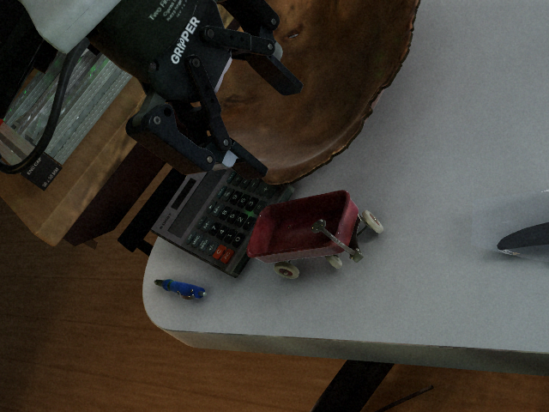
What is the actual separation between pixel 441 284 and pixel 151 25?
264mm

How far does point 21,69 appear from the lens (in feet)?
1.89

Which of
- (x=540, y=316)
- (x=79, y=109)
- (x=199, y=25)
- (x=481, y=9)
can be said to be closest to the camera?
(x=540, y=316)

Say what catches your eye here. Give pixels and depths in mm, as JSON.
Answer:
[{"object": "blue pen", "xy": [190, 293], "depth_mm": 798}, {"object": "red toy cart", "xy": [334, 212], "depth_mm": 696}]

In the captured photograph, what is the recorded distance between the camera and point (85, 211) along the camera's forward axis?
1114 millimetres

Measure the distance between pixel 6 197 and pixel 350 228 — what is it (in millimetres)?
698

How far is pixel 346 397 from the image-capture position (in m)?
1.45

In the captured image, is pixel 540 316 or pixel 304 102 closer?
pixel 540 316

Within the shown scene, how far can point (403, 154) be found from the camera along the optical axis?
0.72m

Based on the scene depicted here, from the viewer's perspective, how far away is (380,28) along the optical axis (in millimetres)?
792

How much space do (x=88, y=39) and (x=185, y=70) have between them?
0.215 feet

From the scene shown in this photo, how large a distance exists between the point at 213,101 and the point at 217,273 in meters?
0.26

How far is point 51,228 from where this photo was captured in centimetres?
108.7

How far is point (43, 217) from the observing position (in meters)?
1.09

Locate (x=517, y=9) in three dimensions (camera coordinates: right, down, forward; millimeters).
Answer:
(202, -163, 723)

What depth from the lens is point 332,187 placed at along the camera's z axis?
76.0 centimetres

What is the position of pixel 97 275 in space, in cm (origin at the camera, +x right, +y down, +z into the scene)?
(-51.5, 20.3, 255.8)

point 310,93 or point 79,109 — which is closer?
point 310,93
